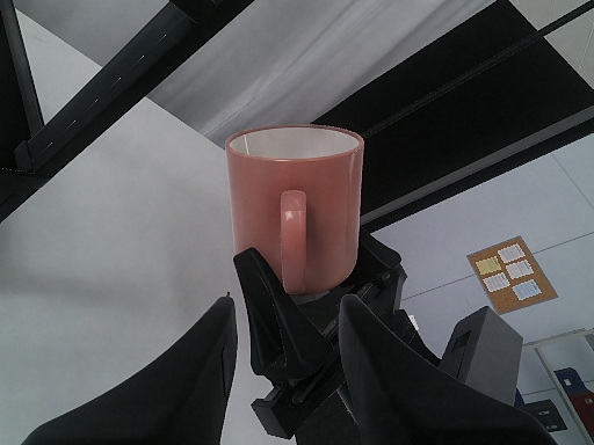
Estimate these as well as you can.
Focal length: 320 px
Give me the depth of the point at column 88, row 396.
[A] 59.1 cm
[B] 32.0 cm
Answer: B
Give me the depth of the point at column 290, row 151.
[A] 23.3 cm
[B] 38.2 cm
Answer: A
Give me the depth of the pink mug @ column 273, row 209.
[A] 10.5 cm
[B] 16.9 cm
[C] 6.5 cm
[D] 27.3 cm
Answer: B
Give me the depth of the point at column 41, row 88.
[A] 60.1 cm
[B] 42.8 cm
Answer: B
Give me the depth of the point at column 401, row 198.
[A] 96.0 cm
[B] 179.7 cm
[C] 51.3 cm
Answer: B
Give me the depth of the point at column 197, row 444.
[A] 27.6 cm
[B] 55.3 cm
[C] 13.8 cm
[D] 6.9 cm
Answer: D
